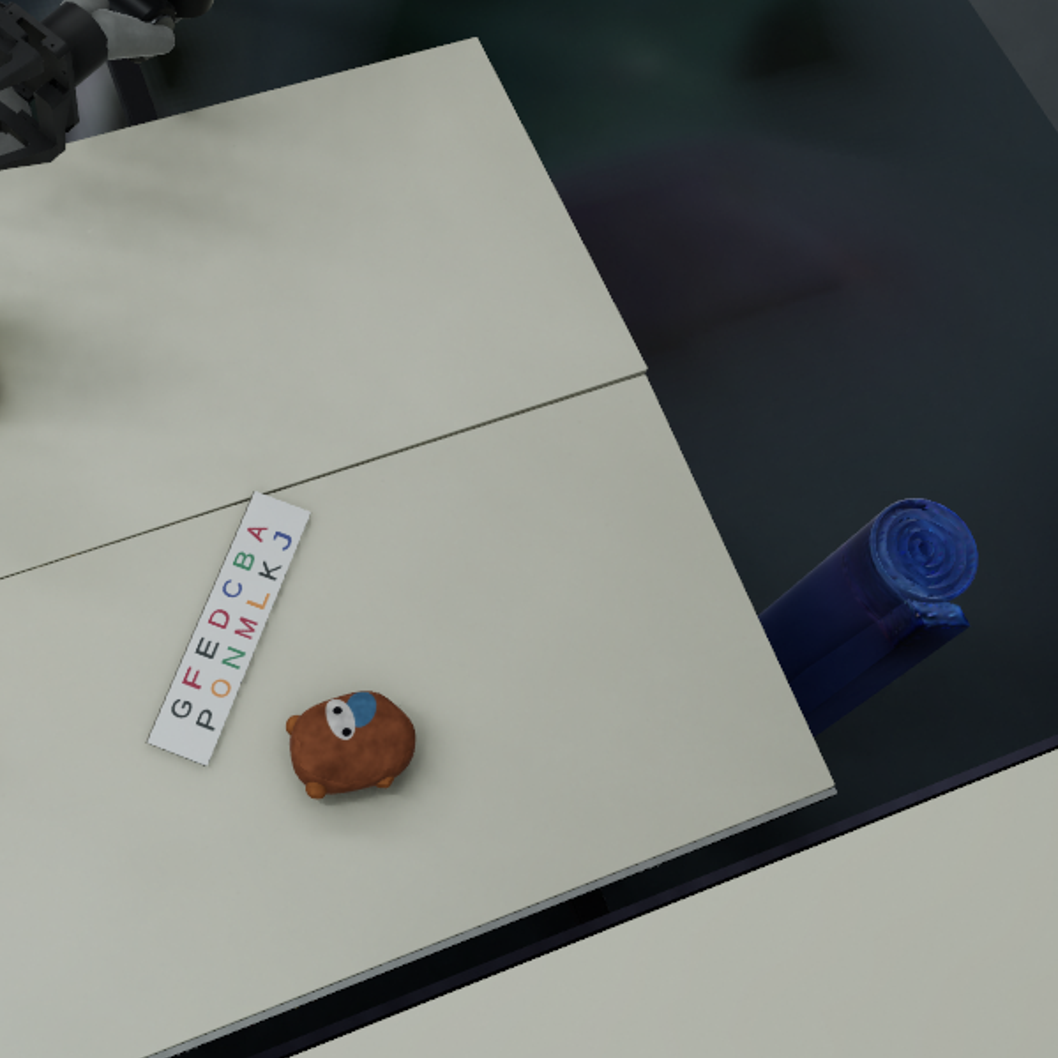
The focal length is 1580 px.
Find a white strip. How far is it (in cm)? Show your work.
Pixel: (274, 544)
Endpoints: (176, 753), (280, 500)
Apparent span = sqrt((280 - 176)^2 + (753 - 500)^2) = 274 px
Real span ≈ 23.0 cm
Depth = focal length * real span / apparent span = 1580 * 23.0 / 274 = 132.6 cm
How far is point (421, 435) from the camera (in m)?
1.373
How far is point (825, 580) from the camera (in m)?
1.514
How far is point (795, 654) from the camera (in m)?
1.618
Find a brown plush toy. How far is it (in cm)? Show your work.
Pixel: (331, 763)
Endpoints: (289, 754), (414, 731)
Apparent span = sqrt((414 - 289)^2 + (754 - 731)^2) = 127 px
Real span ≈ 9.8 cm
Depth = focal length * real span / apparent span = 1580 * 9.8 / 127 = 121.9 cm
